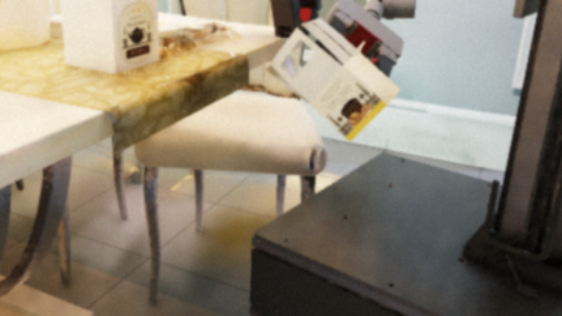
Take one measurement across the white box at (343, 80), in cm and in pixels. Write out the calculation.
Real size: about 20.6 cm
Edges: (291, 35), (380, 112)
Size in the image = sqrt((380 - 291)^2 + (112 - 35)^2) = 118 px
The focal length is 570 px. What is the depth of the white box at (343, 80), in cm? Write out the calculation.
Distance = focal length * real size / size in the image = 570 * 20.6 / 118 = 99.5 cm
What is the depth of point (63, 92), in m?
0.719
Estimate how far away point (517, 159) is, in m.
0.862
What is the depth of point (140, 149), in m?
1.312
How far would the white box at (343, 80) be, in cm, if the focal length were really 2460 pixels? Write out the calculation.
Distance = focal length * real size / size in the image = 2460 * 20.6 / 118 = 429.5 cm
